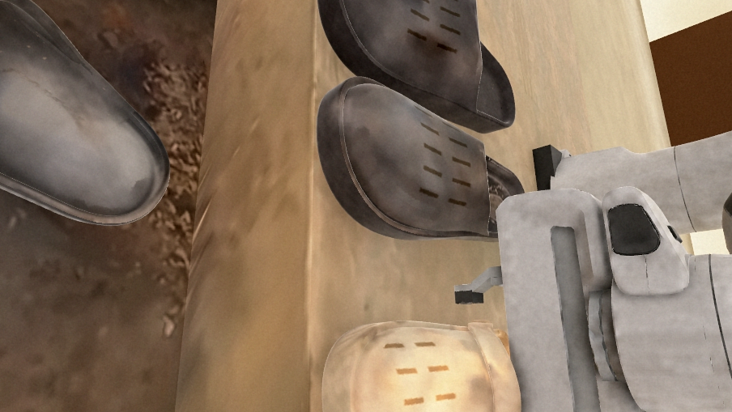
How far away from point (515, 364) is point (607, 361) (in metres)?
0.06

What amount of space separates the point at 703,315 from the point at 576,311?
7.3cm

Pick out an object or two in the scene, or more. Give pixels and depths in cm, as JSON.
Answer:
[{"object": "dark clog", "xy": [414, 164], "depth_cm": 30.5}]

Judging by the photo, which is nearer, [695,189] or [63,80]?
[63,80]

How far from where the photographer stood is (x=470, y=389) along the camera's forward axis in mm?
278

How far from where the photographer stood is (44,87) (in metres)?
0.29

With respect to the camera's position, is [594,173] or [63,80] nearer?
[63,80]

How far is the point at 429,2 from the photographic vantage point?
1.185 ft

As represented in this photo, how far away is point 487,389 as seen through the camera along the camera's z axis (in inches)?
11.12

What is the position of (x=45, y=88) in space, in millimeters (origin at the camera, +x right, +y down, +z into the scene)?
(-213, -78, 288)

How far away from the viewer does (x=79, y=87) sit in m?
0.30

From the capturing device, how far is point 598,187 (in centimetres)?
56.3

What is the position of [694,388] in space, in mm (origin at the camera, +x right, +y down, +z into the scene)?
(164, 91, 217)

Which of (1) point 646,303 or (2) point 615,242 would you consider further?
(2) point 615,242

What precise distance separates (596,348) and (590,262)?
0.05 m

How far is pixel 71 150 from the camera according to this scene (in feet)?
0.96

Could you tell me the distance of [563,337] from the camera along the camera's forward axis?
0.28 meters
